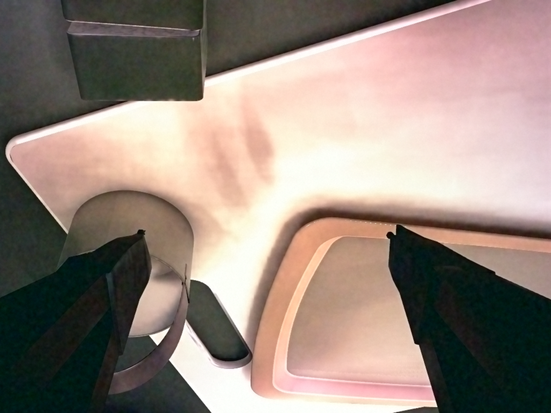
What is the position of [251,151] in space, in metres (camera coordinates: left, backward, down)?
(0.010, -0.212, -0.022)

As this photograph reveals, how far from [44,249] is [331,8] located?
0.556 feet

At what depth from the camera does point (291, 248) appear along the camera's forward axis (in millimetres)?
234

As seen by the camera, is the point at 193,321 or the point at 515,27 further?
the point at 193,321

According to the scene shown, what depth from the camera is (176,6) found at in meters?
0.139

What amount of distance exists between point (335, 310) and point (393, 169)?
92 mm

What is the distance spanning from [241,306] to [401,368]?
4.43 inches

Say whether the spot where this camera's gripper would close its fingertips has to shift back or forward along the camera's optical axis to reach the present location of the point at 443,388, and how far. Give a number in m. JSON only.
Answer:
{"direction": "back", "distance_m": 0.031}

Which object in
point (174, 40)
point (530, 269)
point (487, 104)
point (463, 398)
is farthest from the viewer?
point (530, 269)

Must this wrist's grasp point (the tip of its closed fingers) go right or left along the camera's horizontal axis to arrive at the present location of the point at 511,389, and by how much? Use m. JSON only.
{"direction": "right", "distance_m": 0.041}

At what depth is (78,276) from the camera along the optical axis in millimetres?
115

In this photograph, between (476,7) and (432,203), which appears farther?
(432,203)

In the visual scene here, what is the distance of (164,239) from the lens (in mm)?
210

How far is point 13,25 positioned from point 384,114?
13.5 centimetres

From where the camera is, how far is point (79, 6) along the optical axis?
138 mm

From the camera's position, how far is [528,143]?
0.216 m

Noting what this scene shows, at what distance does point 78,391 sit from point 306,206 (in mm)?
137

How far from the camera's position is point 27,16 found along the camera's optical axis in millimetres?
176

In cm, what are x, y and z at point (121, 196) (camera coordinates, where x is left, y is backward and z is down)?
(6.3, -21.8, -0.4)

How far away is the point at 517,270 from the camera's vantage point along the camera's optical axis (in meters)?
0.264

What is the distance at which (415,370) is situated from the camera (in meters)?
0.322

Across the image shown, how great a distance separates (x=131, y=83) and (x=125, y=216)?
0.070m

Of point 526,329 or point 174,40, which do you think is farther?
point 174,40

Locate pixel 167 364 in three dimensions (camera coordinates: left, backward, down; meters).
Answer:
(0.065, -0.321, 0.096)

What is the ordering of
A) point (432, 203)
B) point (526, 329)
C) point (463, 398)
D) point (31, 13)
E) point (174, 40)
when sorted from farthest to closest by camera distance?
point (432, 203) → point (31, 13) → point (174, 40) → point (463, 398) → point (526, 329)

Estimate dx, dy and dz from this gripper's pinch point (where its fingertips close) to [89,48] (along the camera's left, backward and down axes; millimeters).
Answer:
(49, 2, -52)

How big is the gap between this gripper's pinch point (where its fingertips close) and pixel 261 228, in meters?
0.092
